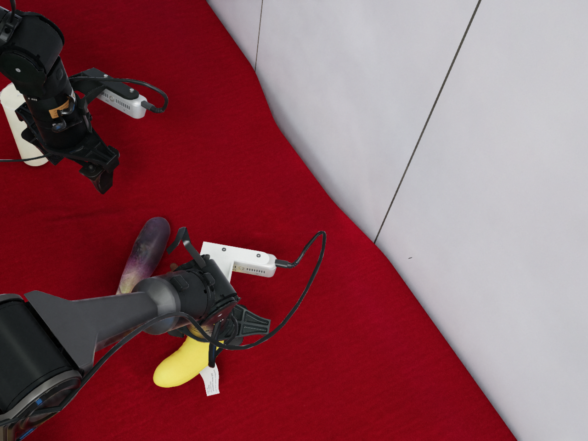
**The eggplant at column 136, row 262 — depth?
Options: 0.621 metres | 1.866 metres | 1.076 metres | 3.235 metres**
1.076 metres

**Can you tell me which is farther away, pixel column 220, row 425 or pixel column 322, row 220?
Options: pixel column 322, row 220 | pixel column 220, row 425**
pixel column 322, row 220

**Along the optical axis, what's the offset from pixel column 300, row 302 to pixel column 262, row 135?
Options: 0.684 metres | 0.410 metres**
0.410 metres

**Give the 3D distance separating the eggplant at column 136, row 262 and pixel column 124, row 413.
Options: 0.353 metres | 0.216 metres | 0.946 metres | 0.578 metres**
0.216 metres

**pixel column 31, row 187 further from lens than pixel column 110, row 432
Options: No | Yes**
Yes

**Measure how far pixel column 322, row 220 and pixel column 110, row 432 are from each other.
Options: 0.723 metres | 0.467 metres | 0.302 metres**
0.467 metres

